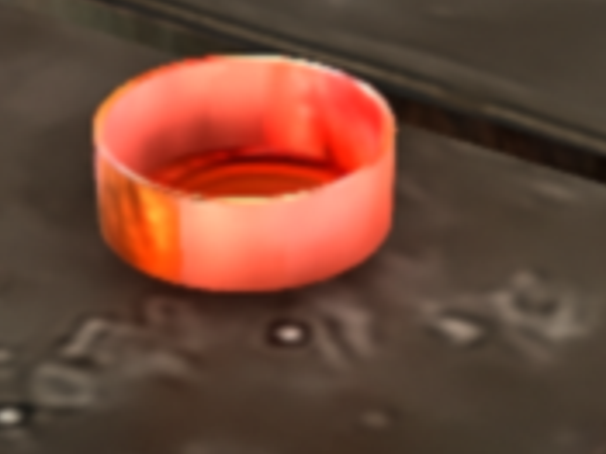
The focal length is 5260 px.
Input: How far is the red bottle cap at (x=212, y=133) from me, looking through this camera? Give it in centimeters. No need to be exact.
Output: Approximately 54 centimeters
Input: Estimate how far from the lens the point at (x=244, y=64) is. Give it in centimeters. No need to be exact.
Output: Approximately 54 centimeters
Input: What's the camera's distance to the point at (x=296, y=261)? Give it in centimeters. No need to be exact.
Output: Approximately 52 centimeters
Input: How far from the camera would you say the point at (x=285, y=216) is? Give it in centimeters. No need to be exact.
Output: Approximately 52 centimeters
